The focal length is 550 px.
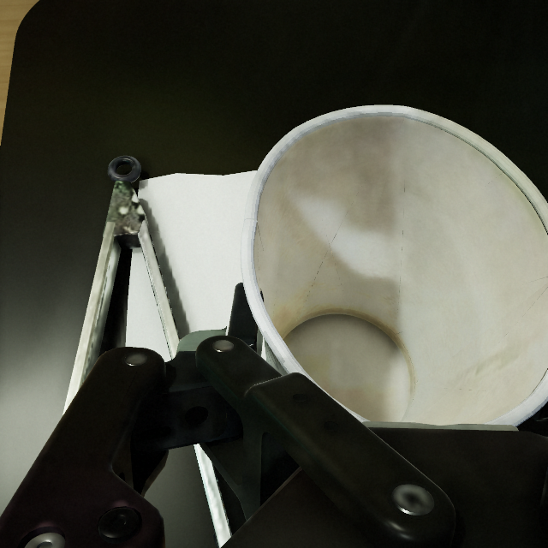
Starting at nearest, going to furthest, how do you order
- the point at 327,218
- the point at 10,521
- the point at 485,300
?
the point at 10,521
the point at 485,300
the point at 327,218

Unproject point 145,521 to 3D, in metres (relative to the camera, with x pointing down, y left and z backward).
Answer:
(0.034, 0.018, -0.076)

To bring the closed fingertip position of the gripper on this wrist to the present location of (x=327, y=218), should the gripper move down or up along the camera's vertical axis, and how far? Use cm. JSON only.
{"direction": "up", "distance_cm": 2.9}

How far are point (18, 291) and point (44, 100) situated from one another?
155 mm

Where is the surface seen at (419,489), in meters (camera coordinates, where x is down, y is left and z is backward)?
(0.030, -0.020, -0.076)

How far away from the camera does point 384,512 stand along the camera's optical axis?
7.3 cm

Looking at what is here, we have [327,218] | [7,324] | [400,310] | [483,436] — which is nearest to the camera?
[483,436]

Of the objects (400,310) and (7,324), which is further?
(7,324)

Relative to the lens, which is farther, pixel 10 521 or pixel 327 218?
pixel 327 218

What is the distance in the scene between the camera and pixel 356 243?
20.4 cm

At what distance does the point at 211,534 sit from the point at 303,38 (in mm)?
365

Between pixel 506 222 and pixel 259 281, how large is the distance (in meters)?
0.071

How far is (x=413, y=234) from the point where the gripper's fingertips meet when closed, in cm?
3.2

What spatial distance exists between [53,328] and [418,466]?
0.276 metres

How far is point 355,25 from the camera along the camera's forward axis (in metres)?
0.448

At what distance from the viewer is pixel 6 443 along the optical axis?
11.44 inches

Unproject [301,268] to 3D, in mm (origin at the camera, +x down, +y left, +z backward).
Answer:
(-2, -10, -206)

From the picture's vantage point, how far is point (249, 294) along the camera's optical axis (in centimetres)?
12.6

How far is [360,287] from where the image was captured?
0.739 ft

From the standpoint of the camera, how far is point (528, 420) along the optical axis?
0.306 metres

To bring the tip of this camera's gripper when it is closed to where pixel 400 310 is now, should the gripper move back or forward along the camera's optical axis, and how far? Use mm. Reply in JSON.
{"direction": "forward", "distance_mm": 47}

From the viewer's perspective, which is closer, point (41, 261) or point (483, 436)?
point (483, 436)

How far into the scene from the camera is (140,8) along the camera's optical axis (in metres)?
0.448

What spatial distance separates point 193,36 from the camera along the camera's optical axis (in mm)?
436

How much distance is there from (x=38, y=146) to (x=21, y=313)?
0.126 metres

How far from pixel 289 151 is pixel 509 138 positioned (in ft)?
1.006

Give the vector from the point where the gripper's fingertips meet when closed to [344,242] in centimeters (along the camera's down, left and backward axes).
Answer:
(-2.1, 0.4, -2.8)
